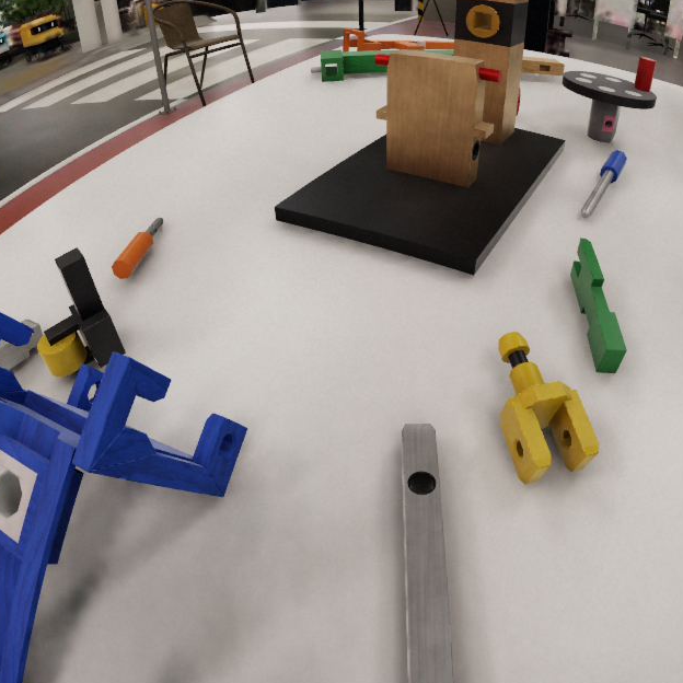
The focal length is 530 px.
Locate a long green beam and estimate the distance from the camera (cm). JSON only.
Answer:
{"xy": [354, 62], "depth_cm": 59.9}

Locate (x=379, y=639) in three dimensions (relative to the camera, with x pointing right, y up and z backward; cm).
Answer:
(1.0, -8.9, -14.1)

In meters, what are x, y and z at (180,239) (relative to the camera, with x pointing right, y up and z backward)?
(-0.103, 0.066, -0.324)

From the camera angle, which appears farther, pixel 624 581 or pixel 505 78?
pixel 505 78

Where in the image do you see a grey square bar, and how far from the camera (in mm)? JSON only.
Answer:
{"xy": [432, 681], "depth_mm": 119}

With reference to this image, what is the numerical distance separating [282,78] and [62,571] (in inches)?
24.62

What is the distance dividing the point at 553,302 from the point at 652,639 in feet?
0.564

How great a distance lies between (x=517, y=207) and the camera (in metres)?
0.312

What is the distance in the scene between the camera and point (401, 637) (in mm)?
141

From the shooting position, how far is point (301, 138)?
0.443 m

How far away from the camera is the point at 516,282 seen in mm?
269

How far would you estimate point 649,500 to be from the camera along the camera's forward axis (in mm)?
167

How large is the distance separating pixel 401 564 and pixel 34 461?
11.8 centimetres

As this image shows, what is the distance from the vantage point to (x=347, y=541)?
6.61 inches

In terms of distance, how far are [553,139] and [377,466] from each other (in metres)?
0.345

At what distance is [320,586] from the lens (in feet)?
0.512

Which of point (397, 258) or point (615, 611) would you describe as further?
point (397, 258)

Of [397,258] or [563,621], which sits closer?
[563,621]

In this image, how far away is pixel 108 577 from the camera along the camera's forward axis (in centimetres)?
16.0

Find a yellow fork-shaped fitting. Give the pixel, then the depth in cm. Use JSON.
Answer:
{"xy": [533, 415], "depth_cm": 17.5}
